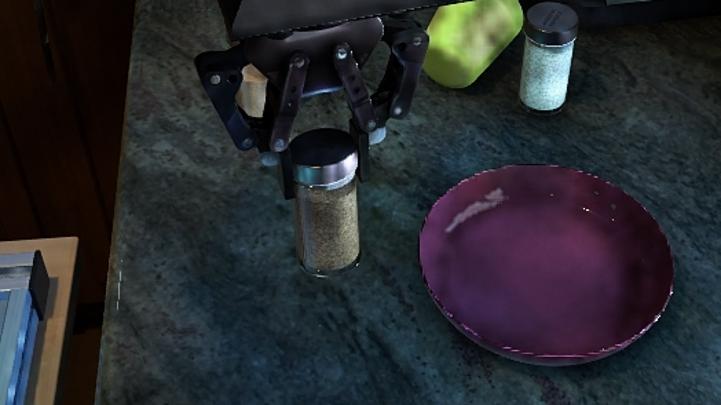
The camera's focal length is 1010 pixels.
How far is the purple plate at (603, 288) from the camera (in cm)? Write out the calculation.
Physical span ≈ 18.3 cm
Edge pixels: (419, 265), (674, 265)
Span in the image = 674 − 419 = 255 px
Distance from the camera = focal length × physical span ÷ span in the image = 1010 × 18.3 ÷ 255 = 72.5 cm
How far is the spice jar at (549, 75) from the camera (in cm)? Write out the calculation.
Physical span ≈ 4.3 cm
Edge pixels: (520, 72), (570, 78)
Span in the image = √((570 − 520)² + (78 − 72)²) = 50 px
Distance from the camera = focal length × physical span ÷ span in the image = 1010 × 4.3 ÷ 50 = 86.9 cm
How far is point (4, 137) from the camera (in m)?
1.436
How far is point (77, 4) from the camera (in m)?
1.308
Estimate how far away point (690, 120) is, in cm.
87.7
